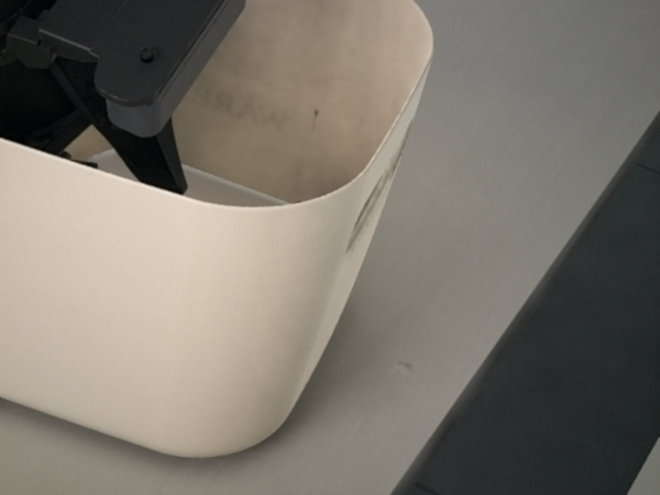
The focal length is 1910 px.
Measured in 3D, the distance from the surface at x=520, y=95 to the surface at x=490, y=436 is ninety centimetres.
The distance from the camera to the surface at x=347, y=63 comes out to eighty-two centimetres.
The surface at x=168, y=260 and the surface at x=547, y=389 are one hundred twenty-seven centimetres apart.
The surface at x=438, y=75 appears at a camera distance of one hundred centimetres.
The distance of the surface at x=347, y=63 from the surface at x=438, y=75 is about nineteen centimetres.
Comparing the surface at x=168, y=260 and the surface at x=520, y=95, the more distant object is the surface at x=520, y=95.
